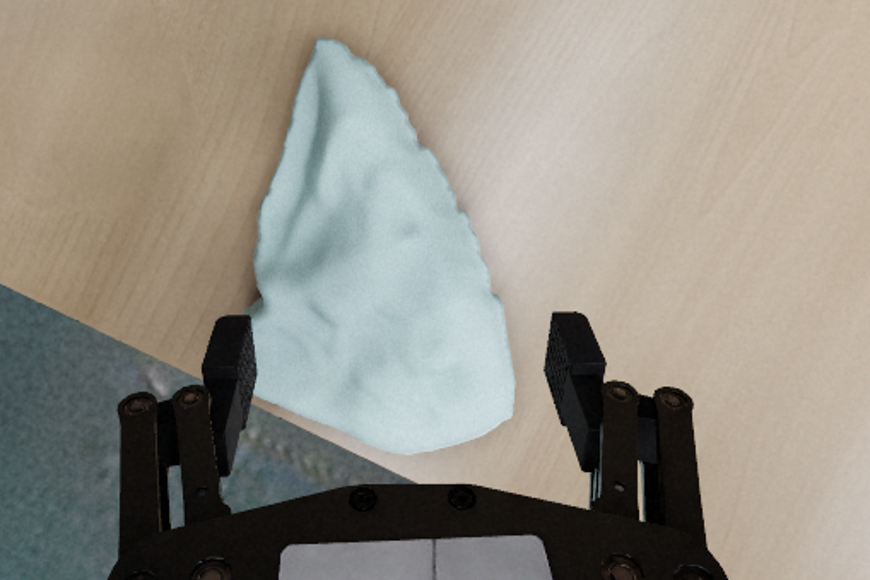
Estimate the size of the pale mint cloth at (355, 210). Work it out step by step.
Actual span ≈ 15.9 cm
Edge pixels: (329, 39), (394, 453)
Span in pixels = √((394 - 329)² + (453 - 39)²) = 419 px
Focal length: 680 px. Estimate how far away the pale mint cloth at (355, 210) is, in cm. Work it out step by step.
Distance from the camera = focal length × actual span / span in pixels = 680 × 15.9 / 419 = 25.8 cm
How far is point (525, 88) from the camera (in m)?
0.266
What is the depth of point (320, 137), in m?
0.249
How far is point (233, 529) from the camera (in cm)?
10.6
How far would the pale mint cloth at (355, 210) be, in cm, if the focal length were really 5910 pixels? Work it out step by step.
Distance from the camera = focal length × actual span / span in pixels = 5910 × 15.9 / 419 = 224.3 cm
